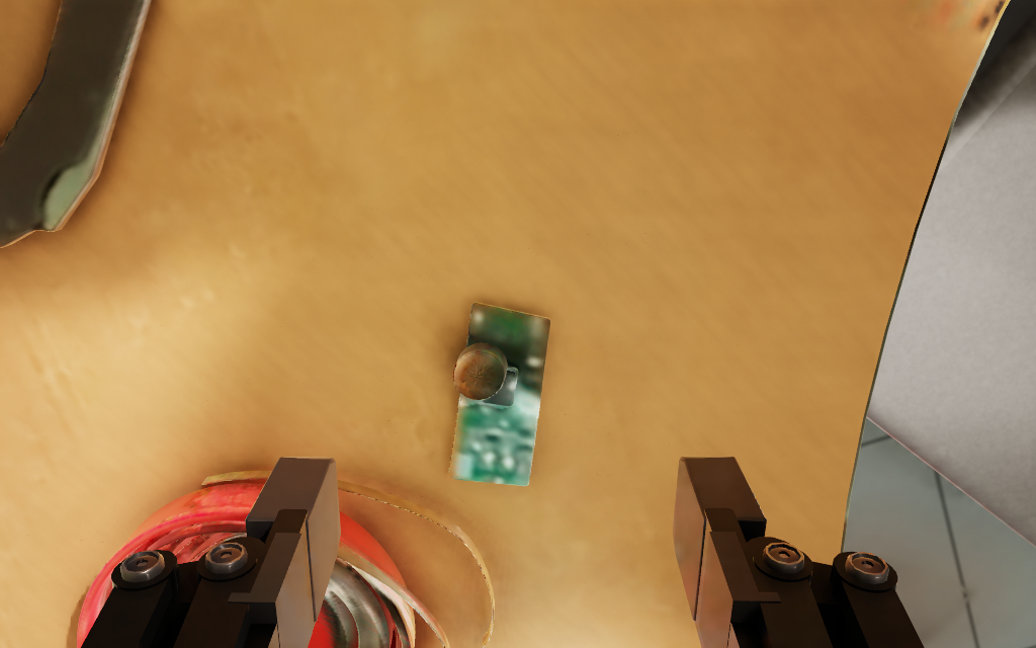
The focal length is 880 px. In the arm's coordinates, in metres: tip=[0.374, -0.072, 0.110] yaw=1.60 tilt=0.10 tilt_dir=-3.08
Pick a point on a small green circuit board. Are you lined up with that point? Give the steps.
Small green circuit board: pixel (507, 395)
Spot straight below the gripper: (511, 343)
Gap right in the image ≈ -0.001 m
Gap up in the image ≈ -0.012 m
Image right, in the arm's axes = (cos(yaw), sin(yaw)) = (cos(1.60), sin(1.60)) = (-0.029, 1.000)
Image up, in the arm's axes = (-sin(yaw), cos(yaw)) = (-1.000, -0.029)
Move = gap right * image right + gap up * image up = -0.001 * (-0.029, 1.000) + (-0.012) * (-1.000, -0.029) = (0.012, -0.001) m
Goal = tip + move = (0.374, -0.072) + (0.012, -0.001) = (0.386, -0.073) m
Length of the move = sqrt(0.012^2 + (-0.001)^2) = 0.012 m
Lined up (within 0.02 m)? 0.012 < 0.02, so yes
